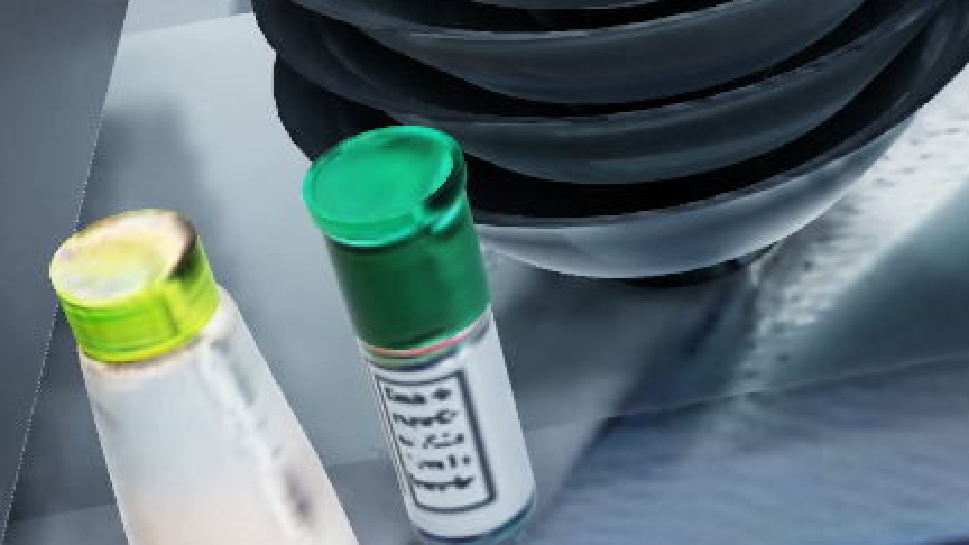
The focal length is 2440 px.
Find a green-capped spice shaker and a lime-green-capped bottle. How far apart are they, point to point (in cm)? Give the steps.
Green-capped spice shaker: pixel (460, 429), depth: about 46.5 cm
Lime-green-capped bottle: pixel (220, 481), depth: about 44.3 cm
Offset across the image: about 4.2 cm
Depth offset = 46.5 - 44.3 = 2.2 cm
Total distance = sqrt(offset across the image^2 + depth offset^2) = sqrt(4.2^2 + 2.2^2) = 4.7 cm
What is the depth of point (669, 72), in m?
0.47
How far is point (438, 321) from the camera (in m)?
0.45
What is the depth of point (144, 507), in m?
0.45
